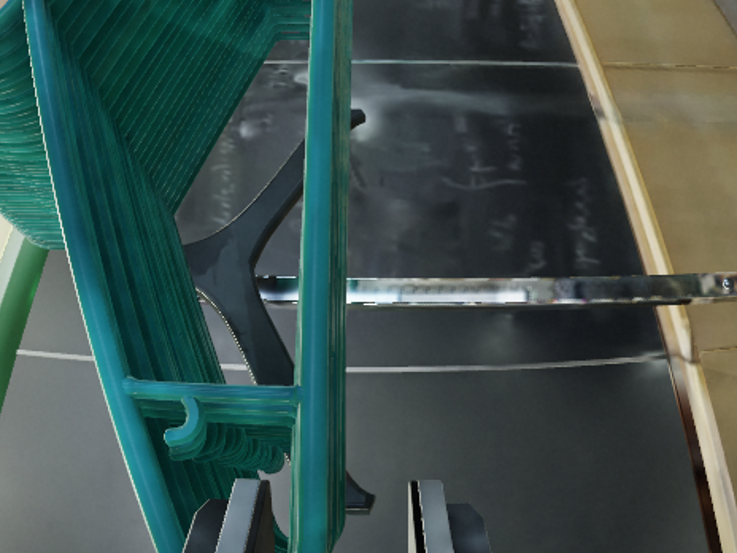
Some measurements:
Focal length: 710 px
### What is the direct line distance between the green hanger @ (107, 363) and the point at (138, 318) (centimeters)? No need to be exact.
Looks like 6 centimeters.

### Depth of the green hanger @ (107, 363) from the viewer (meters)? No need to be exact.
Its depth is about 0.19 meters.

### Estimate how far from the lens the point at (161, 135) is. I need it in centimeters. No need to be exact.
Approximately 40 centimeters.

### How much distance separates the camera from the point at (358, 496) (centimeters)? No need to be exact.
Roughly 43 centimeters.

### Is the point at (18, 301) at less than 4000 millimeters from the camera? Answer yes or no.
yes

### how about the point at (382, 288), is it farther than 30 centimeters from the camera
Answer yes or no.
yes

